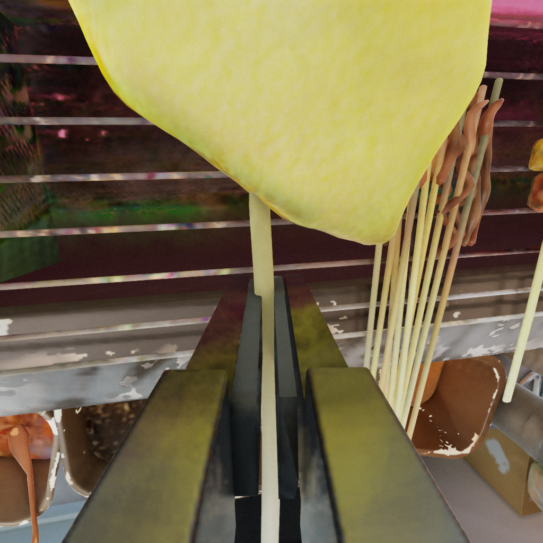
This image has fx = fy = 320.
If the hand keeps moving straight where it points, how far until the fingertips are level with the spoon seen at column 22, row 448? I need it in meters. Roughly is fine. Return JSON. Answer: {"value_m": 0.19}
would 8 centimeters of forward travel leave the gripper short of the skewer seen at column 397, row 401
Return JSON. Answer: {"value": false}
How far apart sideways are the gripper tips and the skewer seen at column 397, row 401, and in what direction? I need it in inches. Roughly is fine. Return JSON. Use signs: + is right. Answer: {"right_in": 3}
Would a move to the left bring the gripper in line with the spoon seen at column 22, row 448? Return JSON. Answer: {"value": true}
